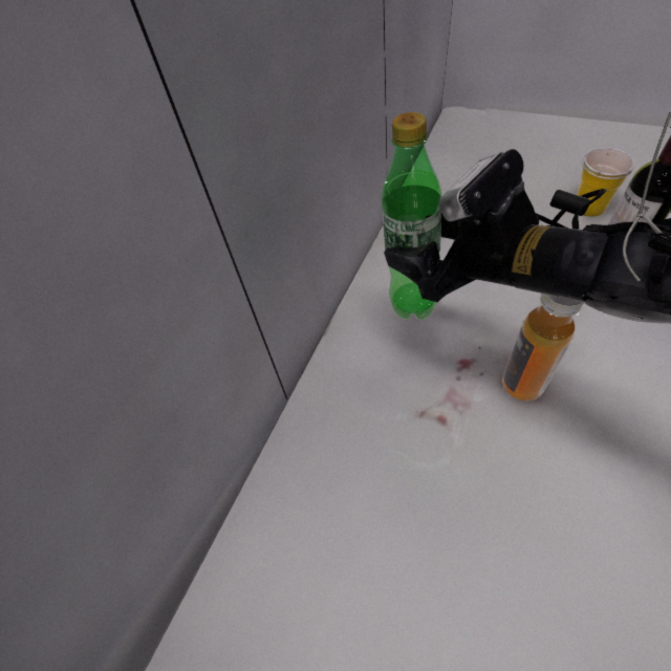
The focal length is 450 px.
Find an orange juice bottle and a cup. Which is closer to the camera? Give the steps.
Orange juice bottle: at (534, 365), depth: about 50.9 cm
Cup: at (607, 160), depth: about 73.3 cm
Depths: 50.9 < 73.3
Answer: orange juice bottle
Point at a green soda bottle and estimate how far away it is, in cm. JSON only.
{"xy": [411, 185], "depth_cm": 42.0}
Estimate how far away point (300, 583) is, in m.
0.486
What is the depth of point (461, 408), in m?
0.584
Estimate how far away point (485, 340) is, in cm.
64.1
